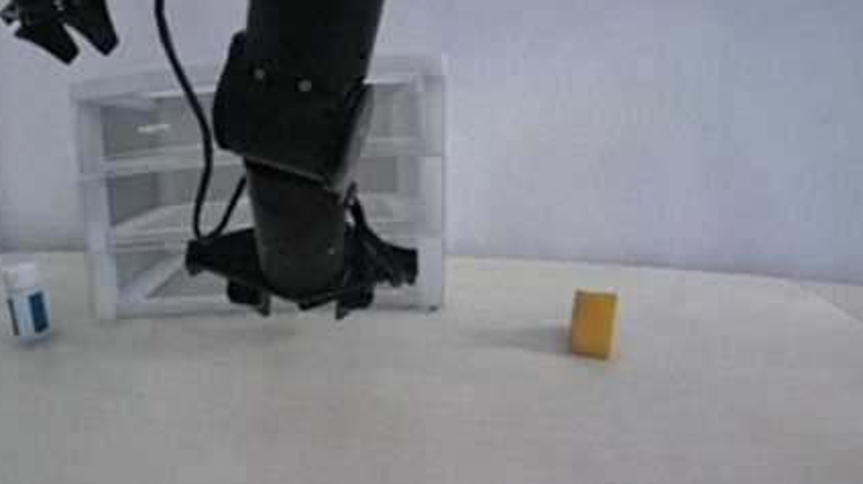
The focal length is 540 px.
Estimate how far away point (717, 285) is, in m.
0.589
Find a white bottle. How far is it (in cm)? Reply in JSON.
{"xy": [29, 306], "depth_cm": 42.8}
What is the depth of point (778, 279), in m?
0.623
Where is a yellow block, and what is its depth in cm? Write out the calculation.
Pixel: (595, 328)
Edges: (587, 357), (595, 292)
Apparent size = √((595 − 587)² + (357 − 292)²) = 65 px
True size ≈ 5.0 cm
Depth = focal length × true size ÷ apparent size = 540 × 5.0 ÷ 65 = 41.5 cm
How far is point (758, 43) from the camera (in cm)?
53.8
